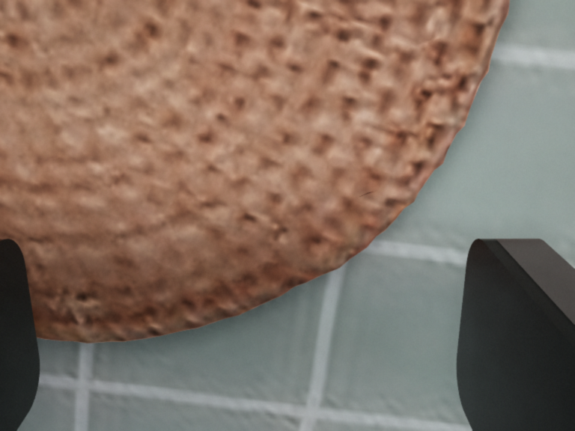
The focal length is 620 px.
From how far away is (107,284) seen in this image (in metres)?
0.113

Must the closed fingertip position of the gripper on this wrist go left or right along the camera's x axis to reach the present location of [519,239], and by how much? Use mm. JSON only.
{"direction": "right", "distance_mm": 30}

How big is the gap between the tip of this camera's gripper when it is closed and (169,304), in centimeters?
4.7

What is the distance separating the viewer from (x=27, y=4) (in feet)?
0.319

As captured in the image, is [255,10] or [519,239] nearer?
[519,239]

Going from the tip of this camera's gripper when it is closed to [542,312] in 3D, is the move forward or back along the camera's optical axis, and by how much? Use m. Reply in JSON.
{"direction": "back", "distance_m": 0.019}

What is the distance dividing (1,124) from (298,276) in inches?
2.25

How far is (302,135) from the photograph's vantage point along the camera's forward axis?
10.4 cm

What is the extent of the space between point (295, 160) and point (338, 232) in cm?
1.5

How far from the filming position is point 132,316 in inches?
4.54

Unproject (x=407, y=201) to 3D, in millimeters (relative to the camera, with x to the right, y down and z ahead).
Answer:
(21, -2, 108)

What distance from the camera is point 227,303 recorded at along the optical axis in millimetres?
114

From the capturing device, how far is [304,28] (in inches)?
3.87

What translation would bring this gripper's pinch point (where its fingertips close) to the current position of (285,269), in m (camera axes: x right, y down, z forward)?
(0.004, -0.003, 0.041)

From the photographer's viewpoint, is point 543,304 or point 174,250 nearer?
point 543,304

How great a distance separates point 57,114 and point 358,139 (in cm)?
5.1

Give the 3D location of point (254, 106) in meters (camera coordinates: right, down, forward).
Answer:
(-0.006, -0.018, 0.102)

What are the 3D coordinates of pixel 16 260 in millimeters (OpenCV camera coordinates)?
(-31, 5, 70)

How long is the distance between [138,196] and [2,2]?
0.037m

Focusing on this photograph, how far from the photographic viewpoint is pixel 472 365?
0.232ft

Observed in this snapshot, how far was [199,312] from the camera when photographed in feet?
0.376

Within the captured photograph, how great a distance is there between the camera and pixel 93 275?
0.112 meters

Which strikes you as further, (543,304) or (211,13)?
(211,13)

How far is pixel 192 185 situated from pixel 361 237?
0.031 meters

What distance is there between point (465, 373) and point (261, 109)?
5.3 cm
